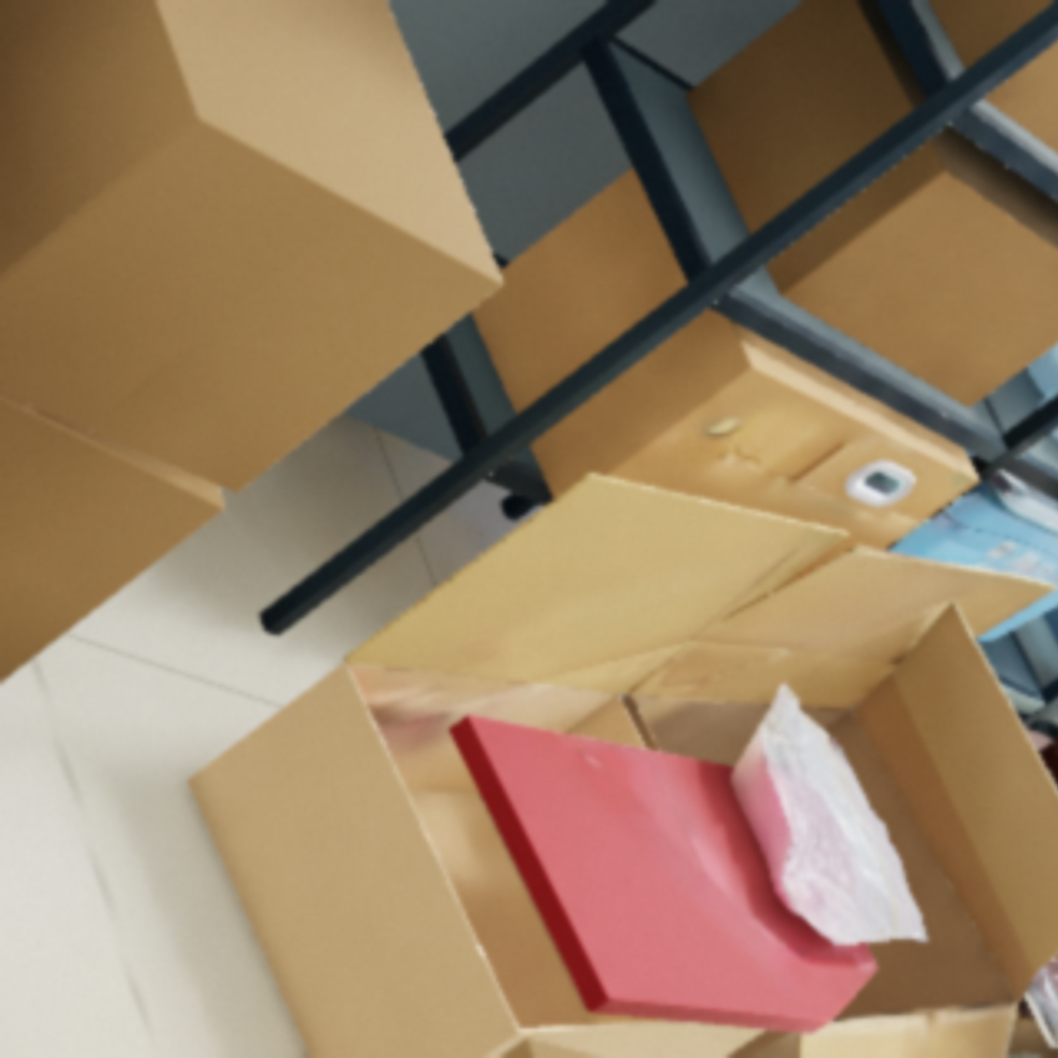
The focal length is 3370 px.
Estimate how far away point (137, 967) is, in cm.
311.0
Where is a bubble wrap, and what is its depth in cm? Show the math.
Pixel: (781, 768)
Edge pixels: (768, 711), (864, 941)
Apparent span = √((864 − 768)² + (941 − 711)²) = 249 px
Real span ≈ 28.0 cm
Distance from the camera = focal length × real span ÷ apparent span = 3370 × 28.0 ÷ 249 = 379.0 cm
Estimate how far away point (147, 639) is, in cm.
346.6
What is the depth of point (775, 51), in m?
3.732
